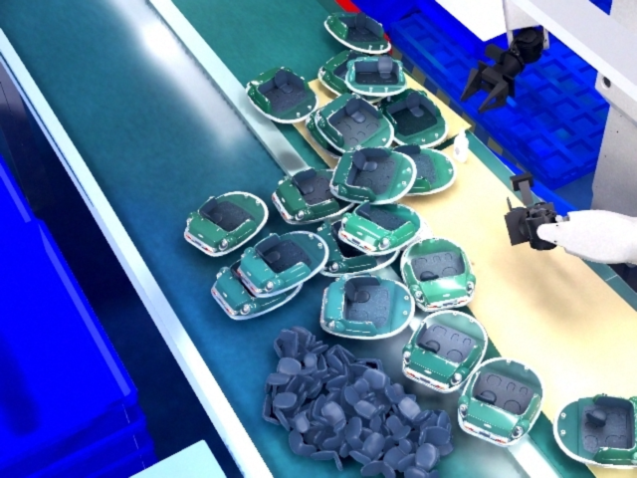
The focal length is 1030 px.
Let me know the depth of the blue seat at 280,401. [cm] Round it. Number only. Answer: 197
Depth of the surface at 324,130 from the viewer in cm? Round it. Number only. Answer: 240
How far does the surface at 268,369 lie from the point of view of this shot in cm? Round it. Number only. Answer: 208
